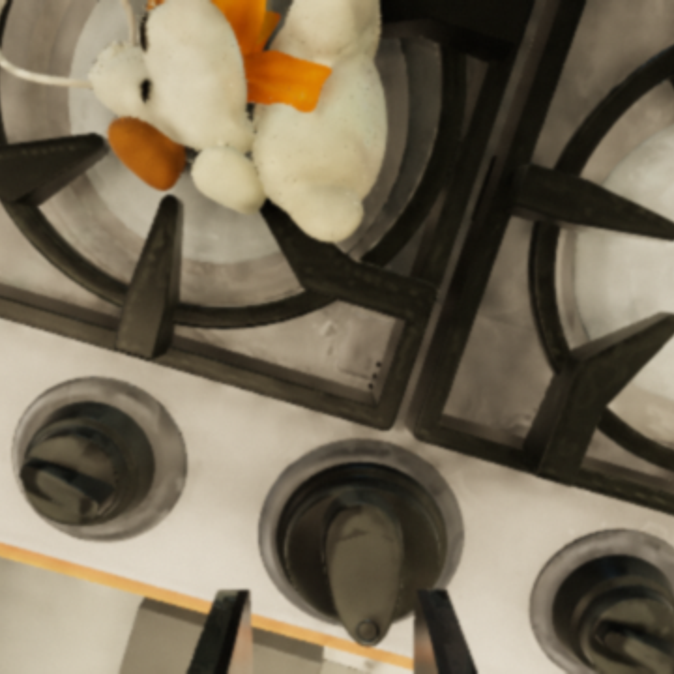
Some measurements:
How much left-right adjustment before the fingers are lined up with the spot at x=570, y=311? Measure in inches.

My estimate is 2.6 in to the right.

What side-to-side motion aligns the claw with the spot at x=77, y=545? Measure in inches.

My estimate is 3.0 in to the left.

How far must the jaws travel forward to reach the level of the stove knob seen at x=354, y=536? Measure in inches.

Roughly 0.8 in.

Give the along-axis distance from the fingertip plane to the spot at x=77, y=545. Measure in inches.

1.6 in along the approach axis.

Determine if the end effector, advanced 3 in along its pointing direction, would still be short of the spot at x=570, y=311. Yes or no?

no

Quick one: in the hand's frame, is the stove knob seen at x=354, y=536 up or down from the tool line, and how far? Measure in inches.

Looks like 0.4 in up.

